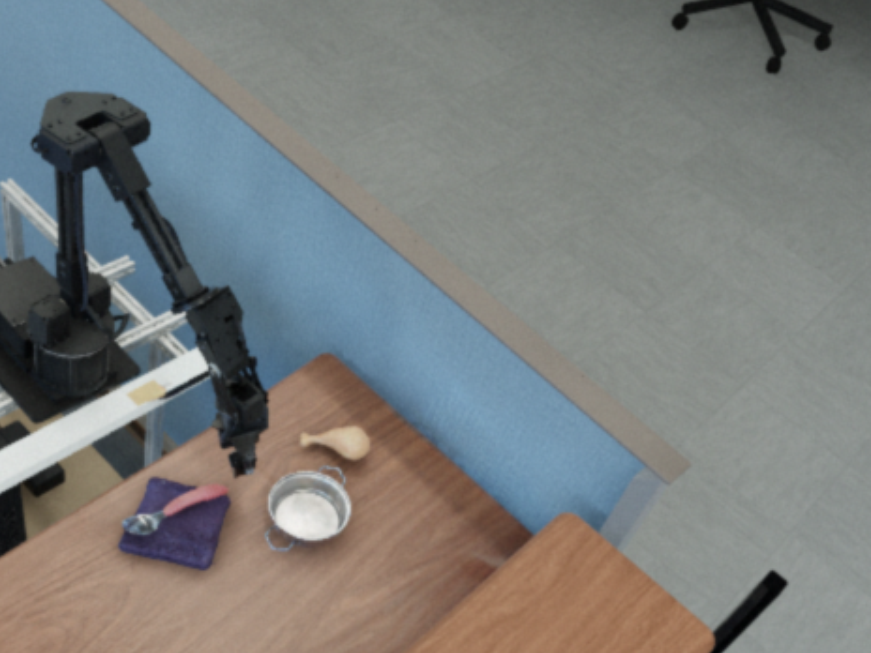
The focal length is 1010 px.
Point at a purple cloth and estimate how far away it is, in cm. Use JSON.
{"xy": [188, 526], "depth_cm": 115.7}
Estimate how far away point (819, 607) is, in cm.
210.1
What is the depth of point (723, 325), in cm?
261.3
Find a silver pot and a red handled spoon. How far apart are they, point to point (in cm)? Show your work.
Silver pot: at (299, 515), depth: about 121.6 cm
Red handled spoon: at (149, 526), depth: about 114.4 cm
Offset across the image: about 16.2 cm
Depth offset = 121.6 - 114.4 = 7.2 cm
Total distance = sqrt(offset across the image^2 + depth offset^2) = sqrt(16.2^2 + 7.2^2) = 17.7 cm
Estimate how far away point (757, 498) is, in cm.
225.6
